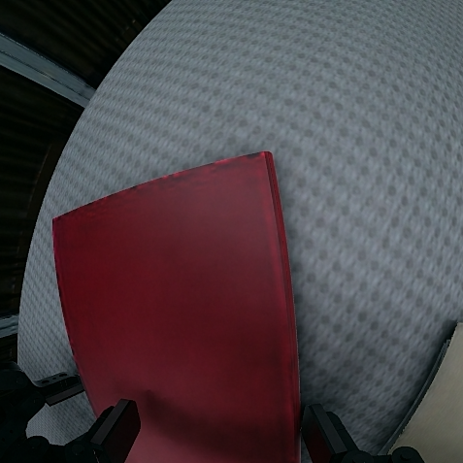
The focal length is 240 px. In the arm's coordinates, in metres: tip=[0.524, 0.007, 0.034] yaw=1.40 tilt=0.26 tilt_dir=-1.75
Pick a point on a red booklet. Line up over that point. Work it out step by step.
Red booklet: pixel (150, 293)
Going straight down, the gripper lands at: (223, 407)
Offset right in the picture ≈ -0.032 m
Offset up in the picture ≈ 0.064 m
Picture right, in the arm's axes = (cos(yaw), sin(yaw)) = (cos(1.40), sin(1.40)) = (0.170, 0.985)
Picture up, in the arm's axes = (-sin(yaw), cos(yaw)) = (-0.985, 0.170)
Move = offset right × picture right + offset up × picture up = -0.032 × (0.170, 0.985) + 0.064 × (-0.985, 0.170) = (-0.068, -0.021) m
New position = tip + move = (0.524, 0.007) + (-0.068, -0.021) = (0.456, -0.014) m
Length of the move = √((-0.068)² + (-0.021)²) = 0.071 m
Lined up to begin with (within 0.02 m)? 0.071 ≥ 0.02, so no
